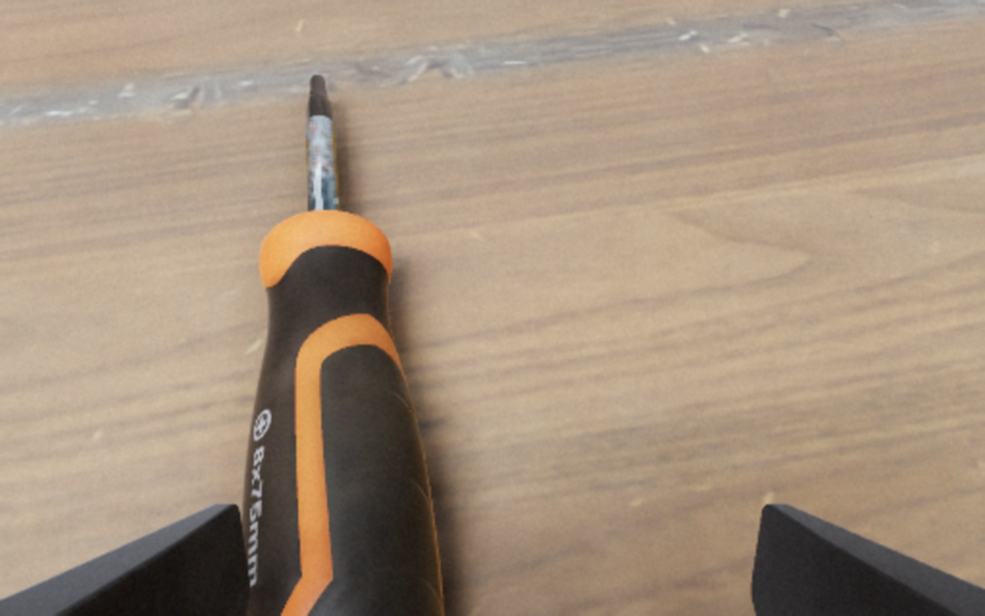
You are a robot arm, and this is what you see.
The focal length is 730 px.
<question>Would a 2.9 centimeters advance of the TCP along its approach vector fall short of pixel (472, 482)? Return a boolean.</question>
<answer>True</answer>
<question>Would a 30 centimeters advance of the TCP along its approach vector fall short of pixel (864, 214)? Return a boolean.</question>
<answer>False</answer>
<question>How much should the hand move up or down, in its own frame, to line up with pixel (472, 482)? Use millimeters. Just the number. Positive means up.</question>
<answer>-36</answer>
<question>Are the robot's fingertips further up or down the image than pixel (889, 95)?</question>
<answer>Down</answer>
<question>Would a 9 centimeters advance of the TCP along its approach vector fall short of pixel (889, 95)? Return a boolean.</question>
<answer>True</answer>
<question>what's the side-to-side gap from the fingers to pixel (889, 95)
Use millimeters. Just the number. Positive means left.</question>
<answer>-132</answer>
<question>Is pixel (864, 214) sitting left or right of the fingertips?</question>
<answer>right</answer>
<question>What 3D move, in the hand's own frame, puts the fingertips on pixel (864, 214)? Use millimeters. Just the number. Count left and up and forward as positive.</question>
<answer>(-108, 13, 134)</answer>
